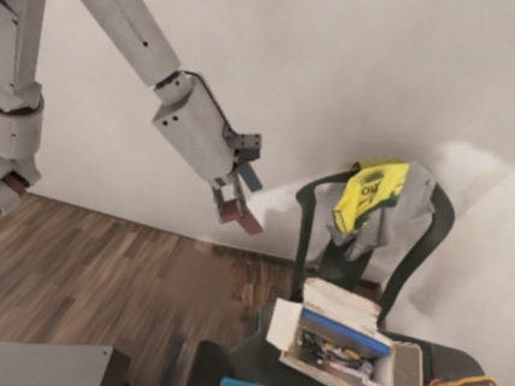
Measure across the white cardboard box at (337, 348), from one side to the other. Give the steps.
Physical size ≈ 20.3 cm
Opposite edges: (320, 382), (363, 297)
Apparent size = √((363 − 320)² + (382 − 297)²) = 95 px
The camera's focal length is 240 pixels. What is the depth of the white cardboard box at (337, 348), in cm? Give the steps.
Distance from the camera = focal length × physical size ÷ apparent size = 240 × 20.3 ÷ 95 = 51.3 cm
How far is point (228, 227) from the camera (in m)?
1.33
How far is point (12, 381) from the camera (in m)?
0.68
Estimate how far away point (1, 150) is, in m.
0.28
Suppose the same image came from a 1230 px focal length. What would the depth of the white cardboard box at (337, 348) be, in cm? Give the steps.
Distance from the camera = focal length × physical size ÷ apparent size = 1230 × 20.3 ÷ 95 = 262.8 cm
